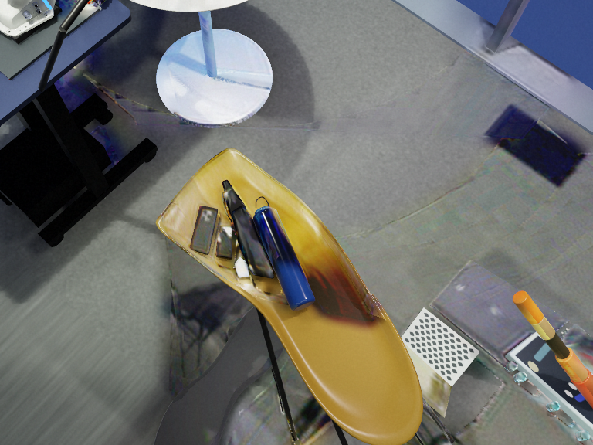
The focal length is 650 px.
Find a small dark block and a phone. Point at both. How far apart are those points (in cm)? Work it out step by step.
Small dark block: at (224, 242), depth ≈ 225.5 cm
Phone: at (205, 218), depth ≈ 229.4 cm
Difference in the image plane ≈ 11.2 cm
Depth difference = 229.4 - 225.5 = 3.9 cm
Total distance = √(difference in the image plane² + depth difference²) = √(11.2² + 3.9²) = 11.9 cm
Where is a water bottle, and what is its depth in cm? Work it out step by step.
Pixel: (294, 290)
Edges: (269, 258), (293, 248)
Size in pixels = √((293 - 269)² + (258 - 248)²) = 26 px
Actual size ≈ 8.8 cm
Depth = focal length · actual size / size in pixels = 650 · 8.8 / 26 = 220.0 cm
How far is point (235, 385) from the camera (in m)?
2.76
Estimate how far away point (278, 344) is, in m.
2.85
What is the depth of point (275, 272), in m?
2.20
